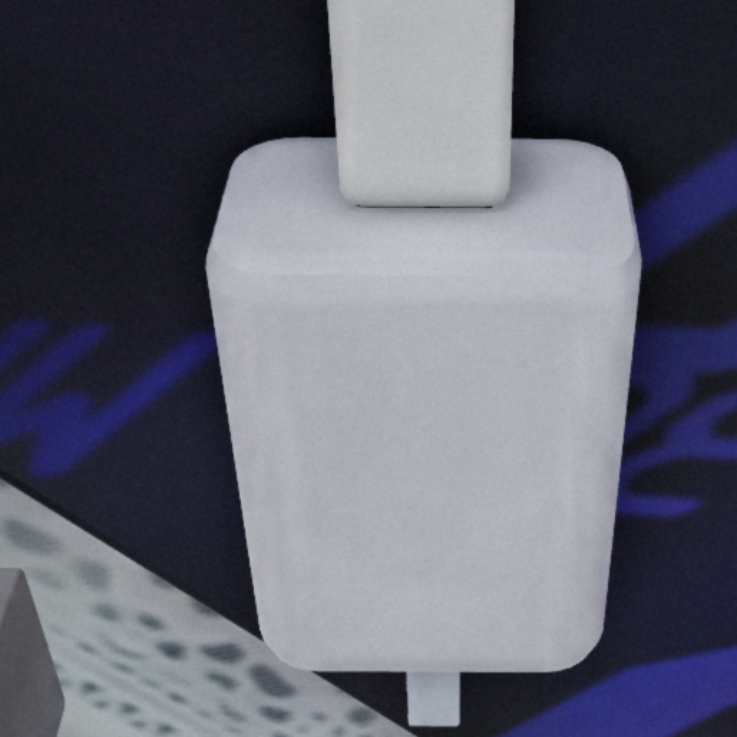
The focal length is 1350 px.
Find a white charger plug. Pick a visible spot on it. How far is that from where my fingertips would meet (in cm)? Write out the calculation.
Where the fingertips would meet: pixel (429, 636), depth ≈ 11.4 cm
White charger plug: pixel (439, 544), depth ≈ 13.8 cm
Ahead = object depth − fingertip depth = 13.8 − 11.4 = 2.4 cm
Right of the fingertips ≈ 0.0 cm
Down from the fingertips ≈ -0.7 cm
Distance = √(ahead² + right² + down²) = √(2.4² + 0.0² + (-0.7)²) = 2.5 cm
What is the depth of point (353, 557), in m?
0.14
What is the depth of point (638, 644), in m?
0.19
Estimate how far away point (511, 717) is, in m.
0.20
